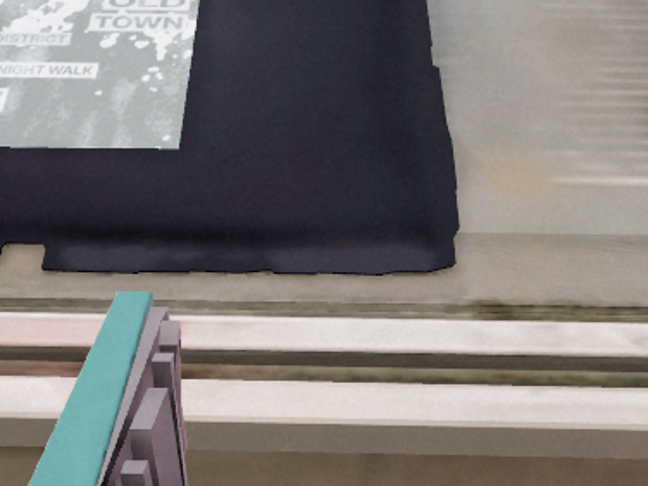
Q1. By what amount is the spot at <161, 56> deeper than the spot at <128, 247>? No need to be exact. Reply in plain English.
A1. Depth-wise, the spot at <161, 56> exceeds the spot at <128, 247> by 8 cm.

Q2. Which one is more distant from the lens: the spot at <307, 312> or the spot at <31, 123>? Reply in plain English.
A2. From the camera's viewpoint, the farther of the spot at <307, 312> and the spot at <31, 123> is the spot at <31, 123>.

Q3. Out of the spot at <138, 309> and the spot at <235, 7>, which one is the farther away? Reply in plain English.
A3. Between the spot at <138, 309> and the spot at <235, 7>, the object deeper in the scene is the spot at <235, 7>.

